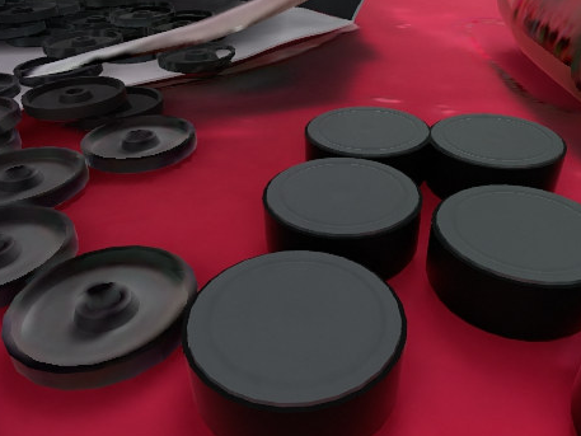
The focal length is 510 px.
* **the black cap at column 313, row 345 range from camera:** 7.4 centimetres.
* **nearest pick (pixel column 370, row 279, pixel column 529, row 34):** Pixel column 370, row 279.
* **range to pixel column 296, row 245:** 10.1 centimetres.
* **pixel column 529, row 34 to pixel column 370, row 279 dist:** 15.7 centimetres.
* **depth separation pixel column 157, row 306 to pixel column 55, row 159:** 5.6 centimetres.
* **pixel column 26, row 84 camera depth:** 20.8 centimetres.
